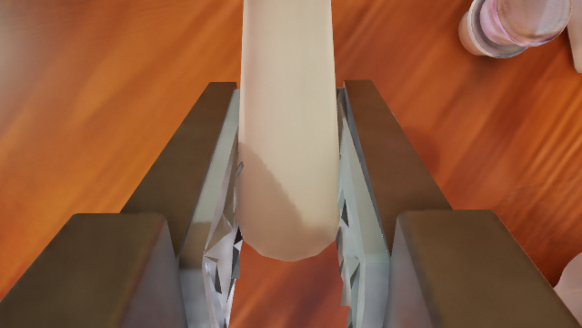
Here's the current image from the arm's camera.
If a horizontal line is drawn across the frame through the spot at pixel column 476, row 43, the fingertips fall below it.
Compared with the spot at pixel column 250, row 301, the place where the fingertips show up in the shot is higher.
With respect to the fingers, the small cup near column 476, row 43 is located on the right.
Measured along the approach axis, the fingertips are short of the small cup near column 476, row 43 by 17.4 centimeters.
